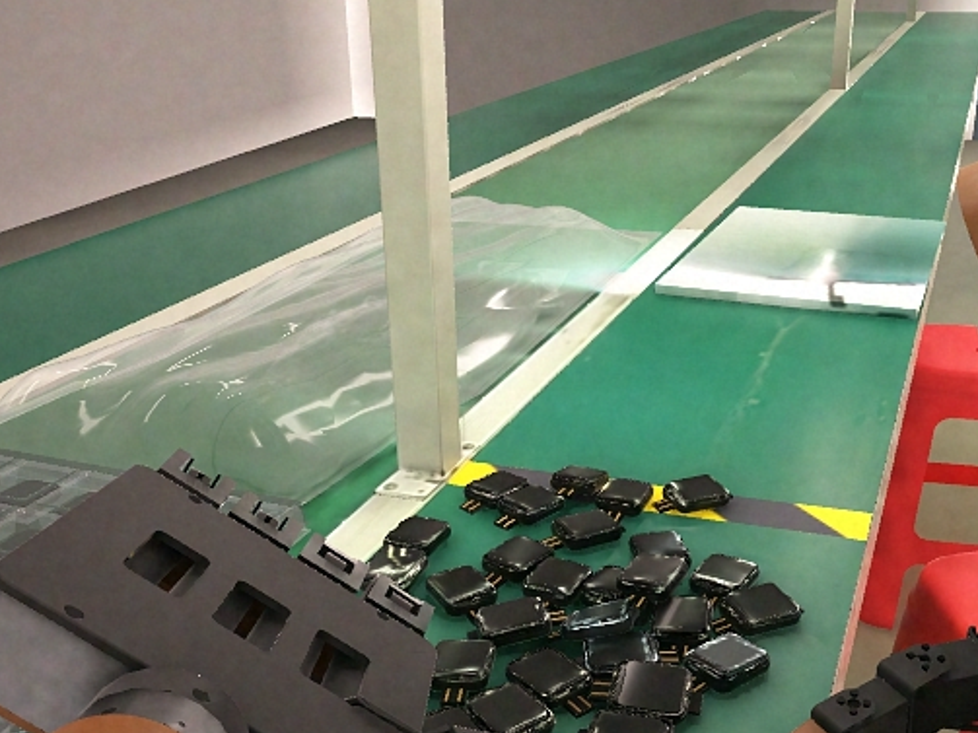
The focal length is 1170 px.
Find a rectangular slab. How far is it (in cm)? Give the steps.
Pixel: (827, 245)
Edges: (694, 247), (931, 270)
Size in the image = sqrt((931 - 694)^2 + (270 - 247)^2) = 238 px
Real size ≈ 28.2 cm
Distance from the camera = focal length * real size / size in the image = 1170 * 28.2 / 238 = 138.6 cm
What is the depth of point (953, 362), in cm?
194.3
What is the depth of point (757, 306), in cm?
126.5
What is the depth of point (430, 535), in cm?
76.5
